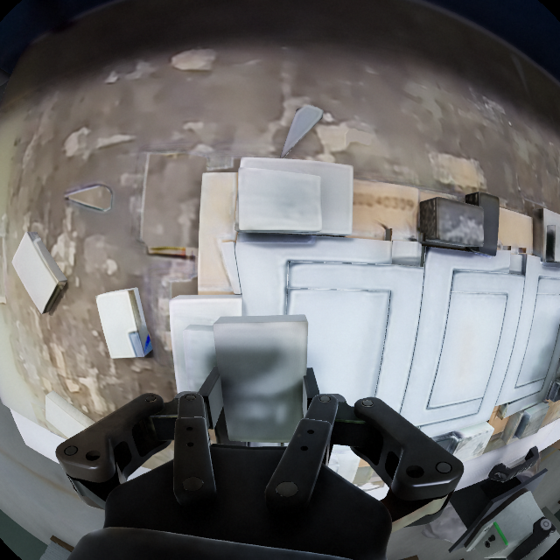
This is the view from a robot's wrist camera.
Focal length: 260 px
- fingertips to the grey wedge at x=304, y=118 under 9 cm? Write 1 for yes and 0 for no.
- 0
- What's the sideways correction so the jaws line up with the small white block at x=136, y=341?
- left: 11.8 cm
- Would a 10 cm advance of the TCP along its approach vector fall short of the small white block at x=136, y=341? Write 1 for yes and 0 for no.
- 0
